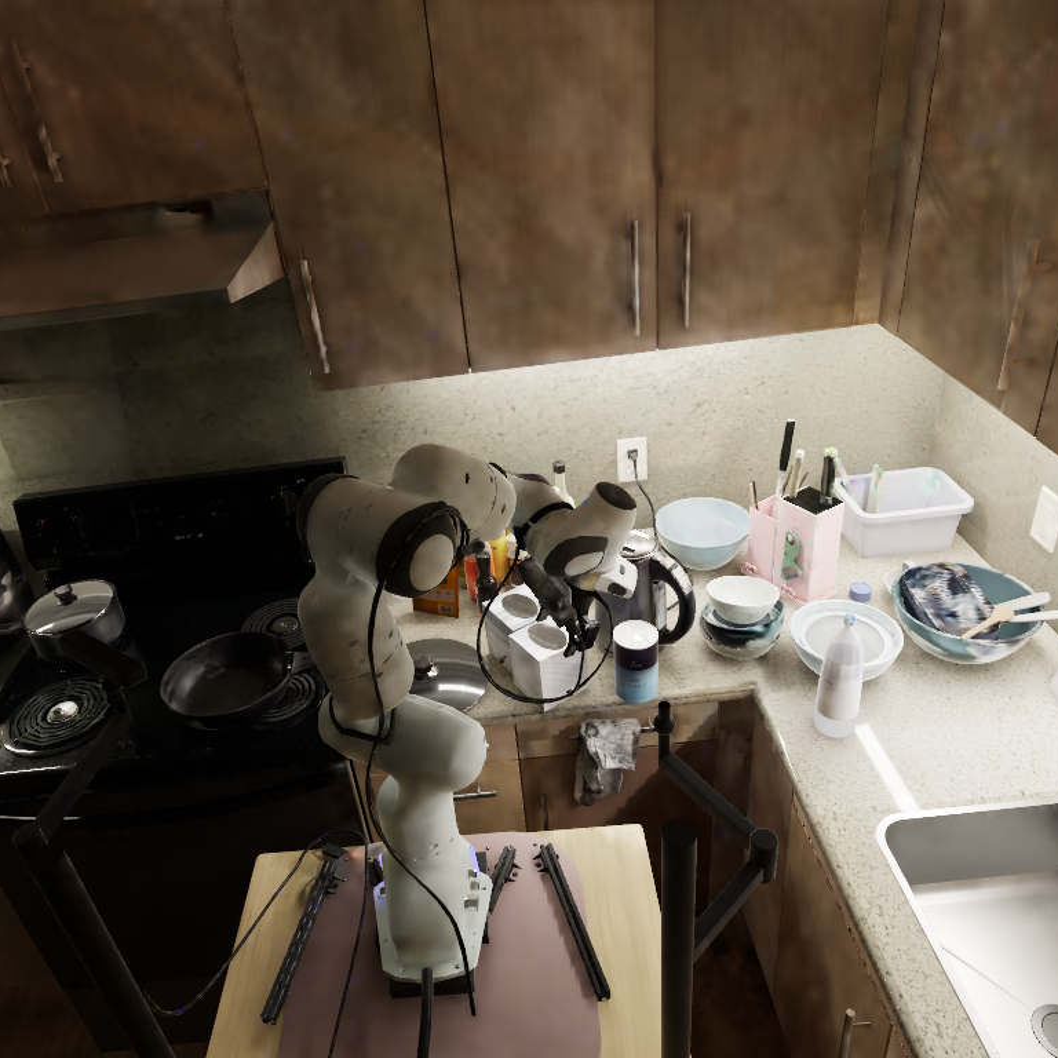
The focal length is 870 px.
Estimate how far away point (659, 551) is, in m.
1.706
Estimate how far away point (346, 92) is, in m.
1.407
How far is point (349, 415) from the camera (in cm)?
201.6
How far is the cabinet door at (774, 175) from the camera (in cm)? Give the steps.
Real size ≈ 37.4 cm
Edges: (656, 175), (869, 175)
Size in pixels = 869 - 656 = 213 px
Depth = focal length · real size / size in pixels = 870 · 37.4 / 213 = 152.8 cm
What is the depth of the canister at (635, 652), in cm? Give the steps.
Real size ≈ 15.9 cm
Edges: (635, 619), (635, 702)
Size in pixels = 702 - 619 = 83 px
Depth = focal length · real size / size in pixels = 870 · 15.9 / 83 = 166.7 cm
